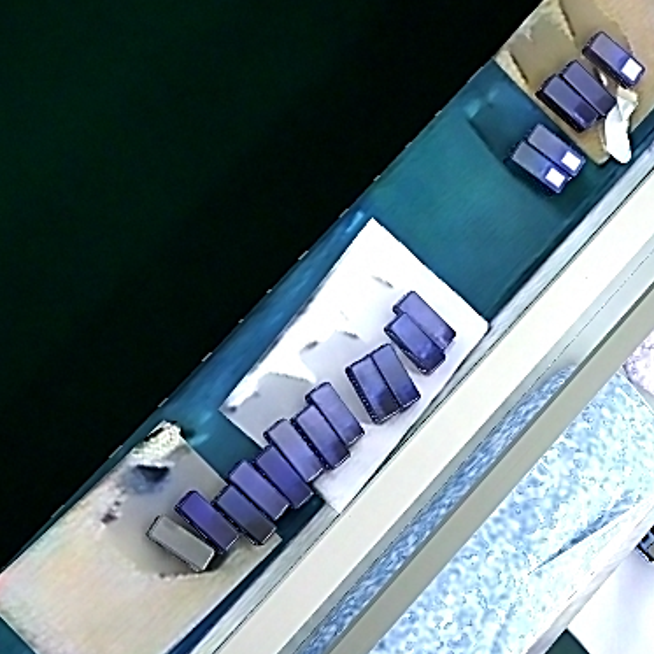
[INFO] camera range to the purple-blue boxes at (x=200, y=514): 4.66 m
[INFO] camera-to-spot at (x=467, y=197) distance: 4.99 m
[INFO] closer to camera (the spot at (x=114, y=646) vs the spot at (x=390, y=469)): the spot at (x=390, y=469)
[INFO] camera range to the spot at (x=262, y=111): 5.74 m
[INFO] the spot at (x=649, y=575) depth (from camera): 4.97 m
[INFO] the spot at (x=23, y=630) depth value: 4.57 m
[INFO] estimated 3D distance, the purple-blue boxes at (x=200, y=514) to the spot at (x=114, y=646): 0.32 m
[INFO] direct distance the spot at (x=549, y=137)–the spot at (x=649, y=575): 1.00 m
